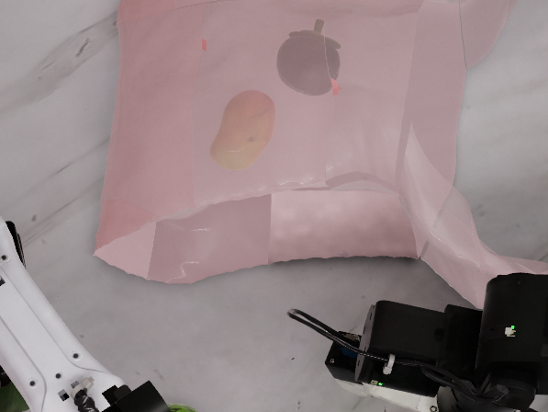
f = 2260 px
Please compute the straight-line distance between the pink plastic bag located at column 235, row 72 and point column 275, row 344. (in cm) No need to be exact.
Looks like 24 cm.

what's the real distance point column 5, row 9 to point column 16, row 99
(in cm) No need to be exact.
Looks like 10 cm.

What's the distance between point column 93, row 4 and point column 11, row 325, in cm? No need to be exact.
Best guess: 70 cm.

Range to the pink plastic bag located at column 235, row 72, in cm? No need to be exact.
Estimated at 192 cm.

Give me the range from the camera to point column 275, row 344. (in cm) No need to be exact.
That's 196 cm.

